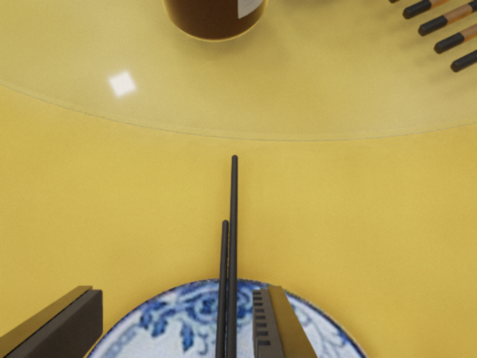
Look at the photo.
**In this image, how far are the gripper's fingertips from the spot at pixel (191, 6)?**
20.1 cm.

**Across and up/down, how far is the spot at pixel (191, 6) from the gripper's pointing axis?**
1.3 cm left and 13.5 cm up.

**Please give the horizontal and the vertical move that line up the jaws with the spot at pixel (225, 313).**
0.8 cm right and 3.8 cm down.

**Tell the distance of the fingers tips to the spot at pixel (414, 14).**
26.6 cm.

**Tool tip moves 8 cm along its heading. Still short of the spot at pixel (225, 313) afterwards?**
Yes.

